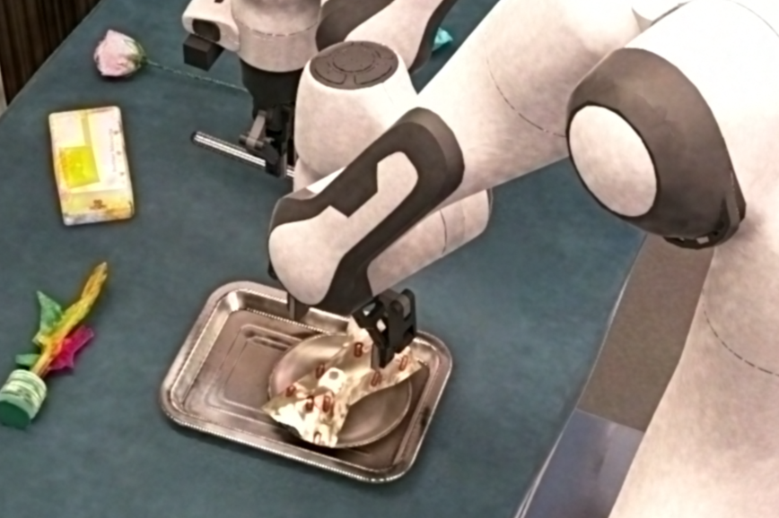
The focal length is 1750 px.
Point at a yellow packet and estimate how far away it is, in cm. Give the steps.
Position in the image: (101, 168)
Opposite edges: (54, 170), (127, 161)
Size in pixels = √((127 − 54)² + (170 − 161)²) = 74 px
Actual size ≈ 7.4 cm
Distance = focal length × actual size / size in pixels = 1750 × 7.4 / 74 = 175.0 cm
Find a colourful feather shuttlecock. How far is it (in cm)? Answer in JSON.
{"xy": [15, 403], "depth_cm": 158.0}
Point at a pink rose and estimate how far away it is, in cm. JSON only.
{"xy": [114, 56], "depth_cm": 187.7}
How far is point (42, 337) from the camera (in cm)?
164.5
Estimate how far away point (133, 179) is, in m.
1.82
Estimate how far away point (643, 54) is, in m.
0.95
